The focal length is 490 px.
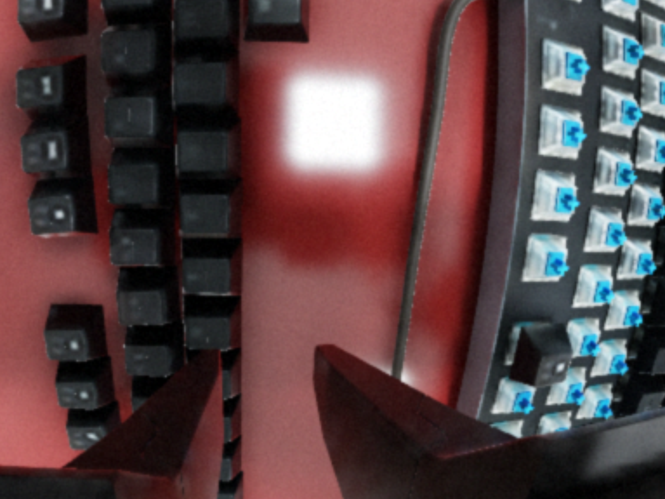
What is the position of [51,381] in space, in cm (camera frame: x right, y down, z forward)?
(-9.7, 4.5, 14.4)

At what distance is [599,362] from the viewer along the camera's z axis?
6.27 inches

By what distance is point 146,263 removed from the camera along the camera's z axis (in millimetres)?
128

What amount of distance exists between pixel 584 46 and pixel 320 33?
0.08m

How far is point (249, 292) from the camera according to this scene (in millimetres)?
148

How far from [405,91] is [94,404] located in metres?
0.14

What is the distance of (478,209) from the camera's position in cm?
15.4

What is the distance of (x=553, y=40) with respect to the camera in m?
0.12

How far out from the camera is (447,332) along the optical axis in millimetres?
165

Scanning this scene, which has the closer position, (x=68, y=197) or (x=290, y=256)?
(x=68, y=197)

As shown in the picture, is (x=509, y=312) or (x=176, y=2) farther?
(x=509, y=312)

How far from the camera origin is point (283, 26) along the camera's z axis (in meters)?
0.12

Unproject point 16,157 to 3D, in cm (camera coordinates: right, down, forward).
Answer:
(-9.3, -3.1, 12.3)

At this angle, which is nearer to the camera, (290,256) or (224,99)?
(224,99)

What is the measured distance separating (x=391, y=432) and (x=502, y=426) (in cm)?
11.0

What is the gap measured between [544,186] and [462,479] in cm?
10.4

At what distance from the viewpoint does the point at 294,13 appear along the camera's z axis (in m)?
0.12
